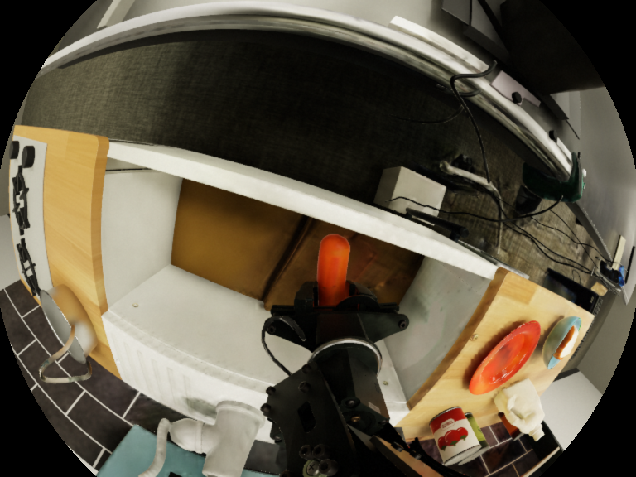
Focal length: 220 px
The bowl at column 551, row 338 and the tap at column 190, row 441 are three hundred seventy-one millimetres apart.
The range from the camera to the white bottle at column 510, row 400 is one hundred forty-six millimetres.
Depth-wise, the pot at column 84, row 328 exceeds the tap at column 190, row 441 by twenty-one millimetres.
Comparing the surface at column 67, row 238 and the bowl at column 551, row 338, the smaller distance from the camera belongs to the surface at column 67, row 238.
The camera depth at the red plate at column 515, row 358 is one hundred forty-nine millimetres.
The camera is separated from the surface at column 122, row 243 by one hundred fifty-nine millimetres.
Going straight from the white bottle at column 510, row 400 to the pot at column 84, row 328 covers four hundred eighty-two millimetres.
